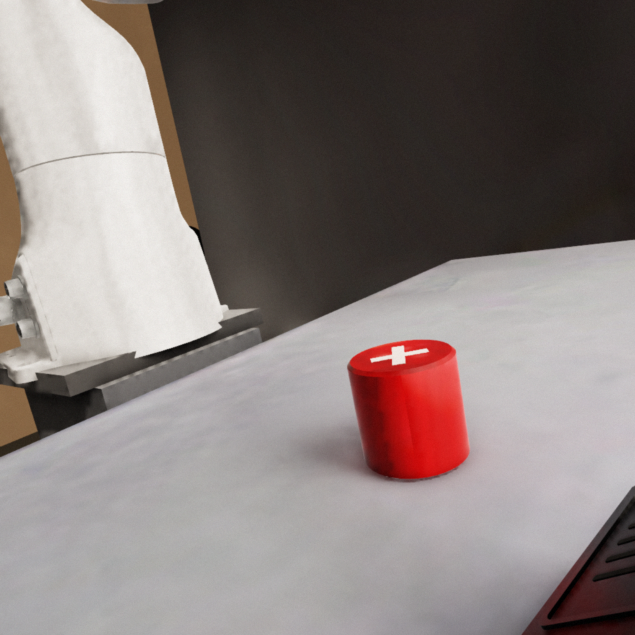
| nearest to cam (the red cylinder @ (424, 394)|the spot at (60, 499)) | The red cylinder @ (424, 394) |
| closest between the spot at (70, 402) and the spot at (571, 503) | The spot at (571, 503) |
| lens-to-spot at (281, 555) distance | 0.110m |
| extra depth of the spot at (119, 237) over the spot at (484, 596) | 0.248m |
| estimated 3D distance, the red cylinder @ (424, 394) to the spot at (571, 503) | 0.040m |
